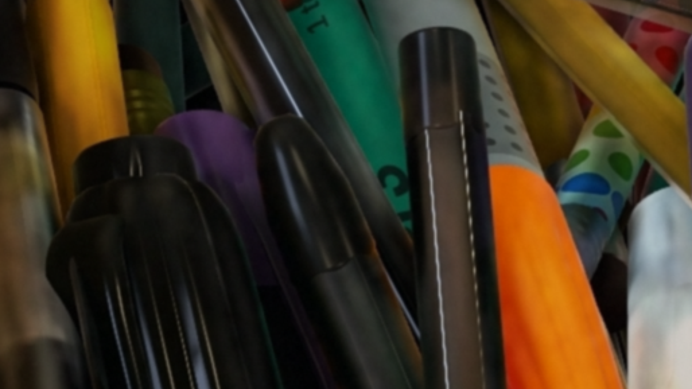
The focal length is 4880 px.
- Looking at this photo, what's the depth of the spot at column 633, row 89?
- approx. 52.1 centimetres
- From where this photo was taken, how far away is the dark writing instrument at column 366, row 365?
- approx. 47.6 centimetres
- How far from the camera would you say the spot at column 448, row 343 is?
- approx. 47.0 centimetres
